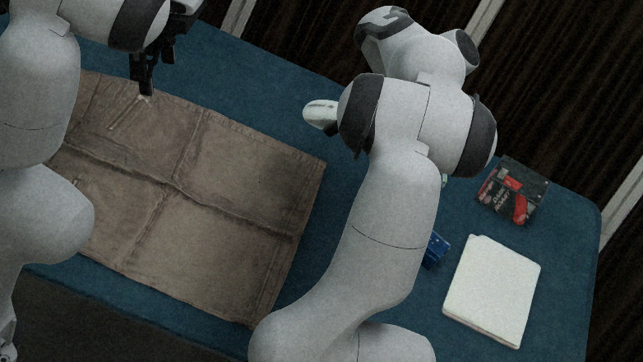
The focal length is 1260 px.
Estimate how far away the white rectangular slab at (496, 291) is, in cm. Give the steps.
True span: about 16.0 cm
Endpoints: (453, 275), (531, 304)
Span in the image = sqrt((531 - 453)^2 + (304 - 275)^2) = 83 px
Depth = focal length * true span / span in the image = 1260 * 16.0 / 83 = 242.9 cm
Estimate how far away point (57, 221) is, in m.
1.602
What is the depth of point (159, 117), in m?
2.325
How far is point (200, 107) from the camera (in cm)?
239.1
